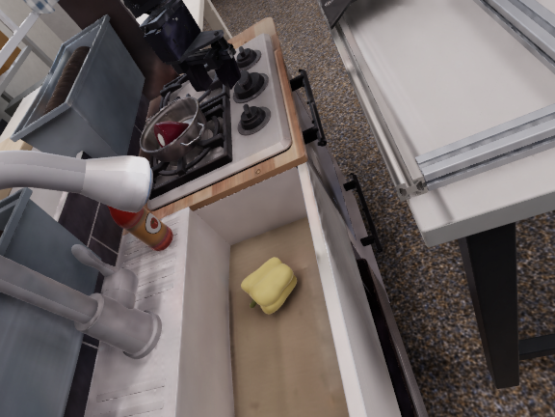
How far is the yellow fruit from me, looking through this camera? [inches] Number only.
16.5

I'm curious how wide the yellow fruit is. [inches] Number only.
2.5

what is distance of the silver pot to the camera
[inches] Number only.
21.2

